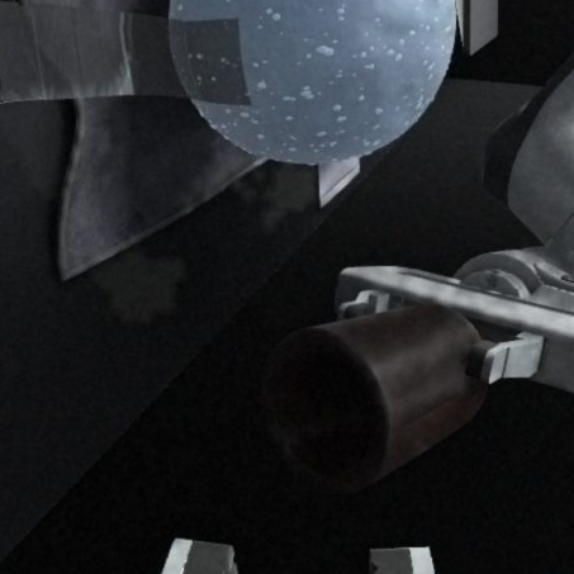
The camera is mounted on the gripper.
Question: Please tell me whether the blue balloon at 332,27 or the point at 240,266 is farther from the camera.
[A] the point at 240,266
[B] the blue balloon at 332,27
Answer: [A] the point at 240,266

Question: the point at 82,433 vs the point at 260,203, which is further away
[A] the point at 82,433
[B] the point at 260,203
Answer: [B] the point at 260,203

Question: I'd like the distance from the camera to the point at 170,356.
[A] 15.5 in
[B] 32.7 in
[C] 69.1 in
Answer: [A] 15.5 in

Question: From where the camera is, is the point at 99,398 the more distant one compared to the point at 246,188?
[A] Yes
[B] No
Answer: [B] No

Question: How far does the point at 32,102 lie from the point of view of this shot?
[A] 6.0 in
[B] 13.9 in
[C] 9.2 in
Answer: [C] 9.2 in

